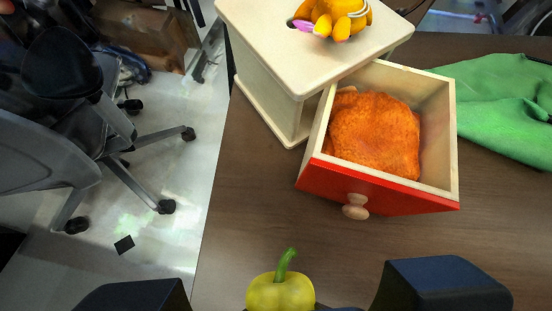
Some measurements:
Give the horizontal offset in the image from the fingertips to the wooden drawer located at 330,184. 5.0 centimeters to the right.
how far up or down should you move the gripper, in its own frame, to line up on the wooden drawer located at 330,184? 6.8 centimeters up.
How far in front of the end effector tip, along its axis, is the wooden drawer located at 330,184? Approx. 5.9 centimeters.
